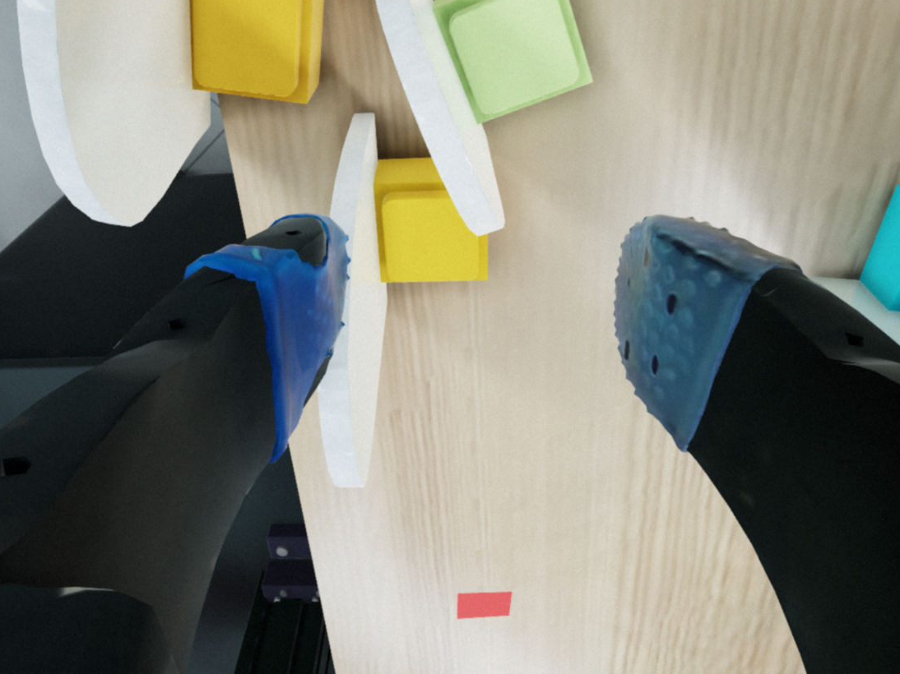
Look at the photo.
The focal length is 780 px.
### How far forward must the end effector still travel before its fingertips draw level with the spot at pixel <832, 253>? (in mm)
approximately 91 millimeters

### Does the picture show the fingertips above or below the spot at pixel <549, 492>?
above

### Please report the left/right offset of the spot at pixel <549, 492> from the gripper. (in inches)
right 1.8 inches

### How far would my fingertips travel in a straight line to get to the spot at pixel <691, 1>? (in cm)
approximately 12.5 centimeters

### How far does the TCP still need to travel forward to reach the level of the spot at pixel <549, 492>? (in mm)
approximately 77 millimeters

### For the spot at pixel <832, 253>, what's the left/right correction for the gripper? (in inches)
right 4.7 inches

